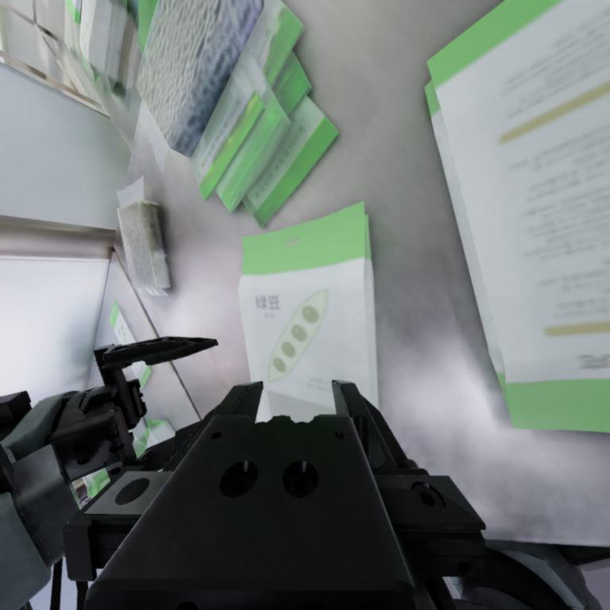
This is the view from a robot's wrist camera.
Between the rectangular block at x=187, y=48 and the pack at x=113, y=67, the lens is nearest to the rectangular block.
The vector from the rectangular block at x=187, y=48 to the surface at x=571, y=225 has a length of 381 mm.
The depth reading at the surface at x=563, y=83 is 96 mm.
